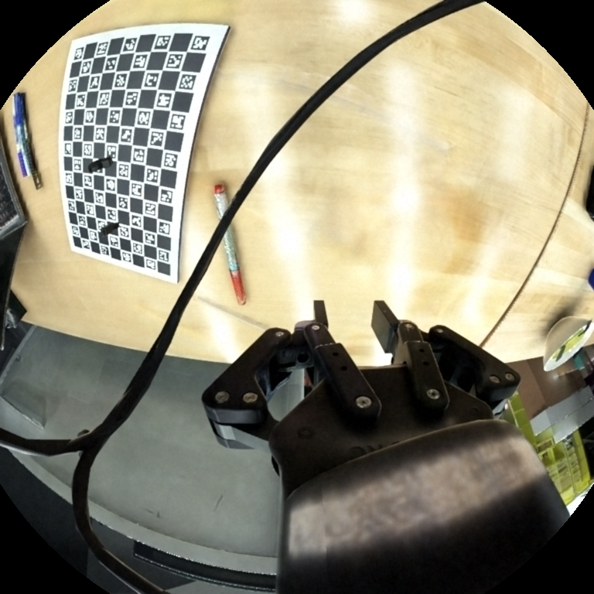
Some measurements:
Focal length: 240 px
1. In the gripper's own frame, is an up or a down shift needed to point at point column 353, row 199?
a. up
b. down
a.
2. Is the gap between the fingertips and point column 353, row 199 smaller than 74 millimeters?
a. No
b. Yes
a.
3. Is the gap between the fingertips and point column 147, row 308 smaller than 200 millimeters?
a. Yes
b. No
b.
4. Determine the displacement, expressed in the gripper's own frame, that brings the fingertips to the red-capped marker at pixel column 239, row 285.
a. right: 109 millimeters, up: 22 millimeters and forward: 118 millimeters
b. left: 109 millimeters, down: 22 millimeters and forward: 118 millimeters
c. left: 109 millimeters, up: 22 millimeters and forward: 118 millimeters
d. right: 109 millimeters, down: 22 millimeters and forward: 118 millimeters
b.
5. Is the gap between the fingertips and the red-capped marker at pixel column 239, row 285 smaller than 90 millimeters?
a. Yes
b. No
b.
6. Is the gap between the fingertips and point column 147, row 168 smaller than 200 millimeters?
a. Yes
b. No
b.
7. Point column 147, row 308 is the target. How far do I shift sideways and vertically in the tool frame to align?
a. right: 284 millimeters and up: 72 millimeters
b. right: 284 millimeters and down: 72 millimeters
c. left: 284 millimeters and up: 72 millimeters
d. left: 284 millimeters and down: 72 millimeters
d.
